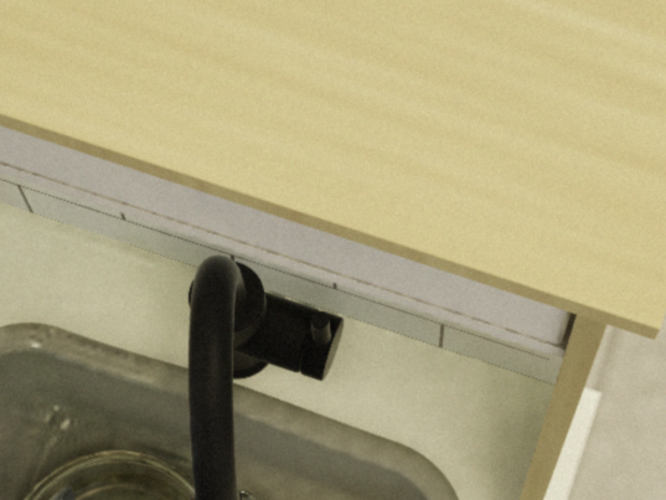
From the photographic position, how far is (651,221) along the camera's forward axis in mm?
480

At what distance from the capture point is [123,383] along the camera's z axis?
36.24 inches

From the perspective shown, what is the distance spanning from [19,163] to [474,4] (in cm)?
18.8

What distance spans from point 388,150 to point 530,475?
0.975 feet

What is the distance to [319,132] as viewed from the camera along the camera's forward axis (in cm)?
48.9

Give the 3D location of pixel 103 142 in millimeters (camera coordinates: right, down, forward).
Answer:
(-54, -26, 489)

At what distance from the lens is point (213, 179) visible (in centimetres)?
48.5

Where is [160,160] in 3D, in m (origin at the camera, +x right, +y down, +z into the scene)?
(-0.041, -0.021, 0.487)

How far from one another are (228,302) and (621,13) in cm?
31.3

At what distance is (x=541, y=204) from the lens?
48.2cm

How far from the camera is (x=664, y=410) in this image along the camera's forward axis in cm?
160.4

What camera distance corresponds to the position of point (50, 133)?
0.49 m

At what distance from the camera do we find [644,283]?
0.47 metres
